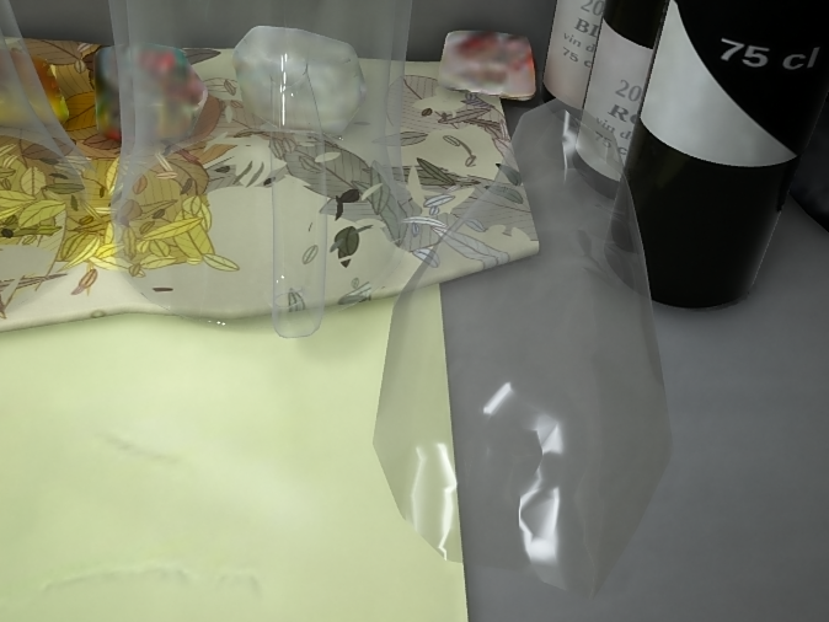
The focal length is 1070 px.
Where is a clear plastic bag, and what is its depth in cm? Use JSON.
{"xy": [541, 393], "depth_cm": 40.6}
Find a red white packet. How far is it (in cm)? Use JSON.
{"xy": [481, 74], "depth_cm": 63.1}
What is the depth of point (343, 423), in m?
0.445
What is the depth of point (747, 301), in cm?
51.9
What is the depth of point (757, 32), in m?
0.412
